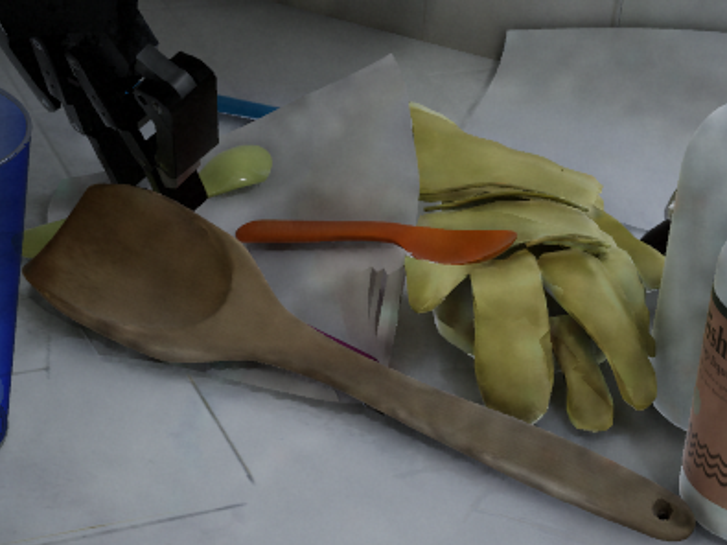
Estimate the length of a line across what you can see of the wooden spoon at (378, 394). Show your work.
Actual size ≈ 28.7 cm
Edge pixels: (60, 226), (637, 532)
Apparent size = √((637 − 60)² + (532 − 226)²) = 653 px
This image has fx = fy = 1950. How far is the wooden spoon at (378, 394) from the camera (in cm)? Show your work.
Distance from the camera = focal length × actual size ÷ apparent size = 1950 × 28.7 ÷ 653 = 85.7 cm
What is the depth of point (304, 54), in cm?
108.2
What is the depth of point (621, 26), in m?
1.077
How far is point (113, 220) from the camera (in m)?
0.849
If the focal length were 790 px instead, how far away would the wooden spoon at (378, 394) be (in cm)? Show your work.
Distance from the camera = focal length × actual size ÷ apparent size = 790 × 28.7 ÷ 653 = 34.7 cm
